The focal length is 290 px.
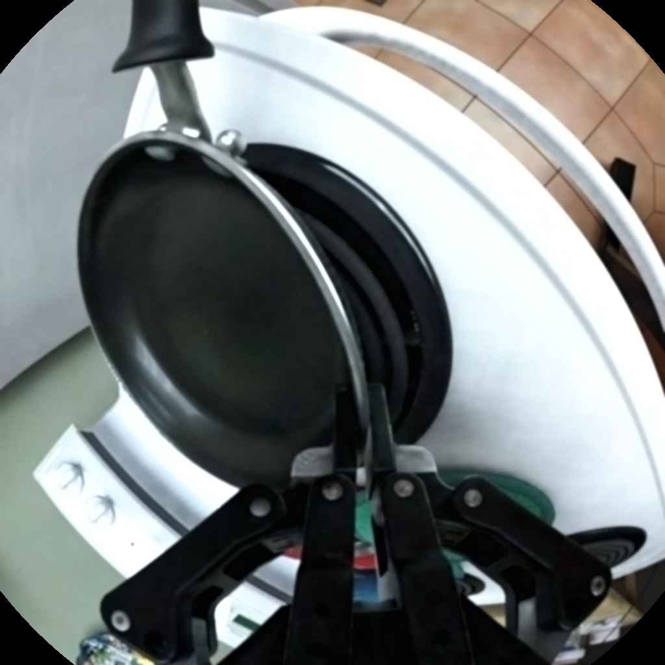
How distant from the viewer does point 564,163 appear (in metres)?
0.117

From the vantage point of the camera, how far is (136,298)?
0.174m

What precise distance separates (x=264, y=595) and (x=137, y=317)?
1.527 feet

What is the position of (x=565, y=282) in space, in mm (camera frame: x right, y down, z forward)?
(93, -20, 89)

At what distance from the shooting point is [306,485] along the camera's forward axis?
0.071 meters

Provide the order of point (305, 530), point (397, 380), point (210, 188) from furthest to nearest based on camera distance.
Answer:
point (397, 380) → point (210, 188) → point (305, 530)

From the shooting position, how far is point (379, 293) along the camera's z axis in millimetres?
124

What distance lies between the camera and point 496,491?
0.060 m

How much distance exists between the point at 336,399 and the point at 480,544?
0.227ft

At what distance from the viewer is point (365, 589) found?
27.2 centimetres

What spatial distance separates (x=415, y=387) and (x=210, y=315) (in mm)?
121

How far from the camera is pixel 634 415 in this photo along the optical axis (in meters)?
0.093

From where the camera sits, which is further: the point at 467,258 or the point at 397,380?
the point at 397,380

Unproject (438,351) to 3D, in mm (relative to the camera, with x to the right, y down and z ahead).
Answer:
(50, 9, 131)

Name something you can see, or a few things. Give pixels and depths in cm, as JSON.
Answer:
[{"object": "oven door", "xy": [507, 94], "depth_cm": 10.2}, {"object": "black frying pan", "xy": [271, 349], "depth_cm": 13.7}, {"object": "stove knob", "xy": [72, 480], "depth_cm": 27.9}]

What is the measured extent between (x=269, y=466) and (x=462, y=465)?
127 mm

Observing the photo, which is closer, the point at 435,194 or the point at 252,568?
the point at 252,568

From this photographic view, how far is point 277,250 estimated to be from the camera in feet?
0.365
